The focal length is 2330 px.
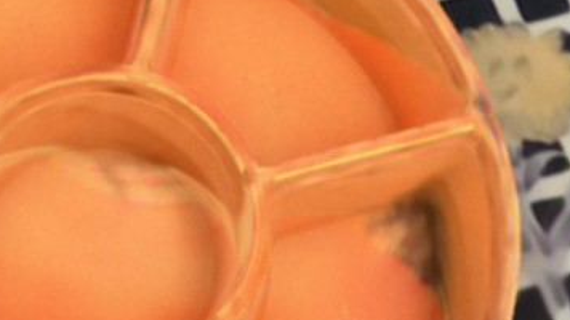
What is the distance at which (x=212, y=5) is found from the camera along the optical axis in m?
0.621

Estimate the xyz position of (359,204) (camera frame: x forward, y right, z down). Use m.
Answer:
(0.606, 0.019, 0.011)

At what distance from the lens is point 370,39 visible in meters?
0.608

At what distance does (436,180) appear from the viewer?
59.9cm

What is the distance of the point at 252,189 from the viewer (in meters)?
0.557

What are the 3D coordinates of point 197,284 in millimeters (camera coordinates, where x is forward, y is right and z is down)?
(603, -23, 32)

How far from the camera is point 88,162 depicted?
1.998ft

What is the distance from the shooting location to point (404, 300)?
0.607 meters

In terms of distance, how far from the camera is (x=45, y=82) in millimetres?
559

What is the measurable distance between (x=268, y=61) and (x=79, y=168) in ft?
0.190

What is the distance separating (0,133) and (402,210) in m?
0.111

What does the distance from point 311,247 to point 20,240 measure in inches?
2.99

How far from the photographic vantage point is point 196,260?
605mm

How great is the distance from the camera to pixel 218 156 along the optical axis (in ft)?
1.869

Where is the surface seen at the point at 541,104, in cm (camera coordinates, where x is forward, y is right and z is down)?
(62.6, 6.9, -1.5)
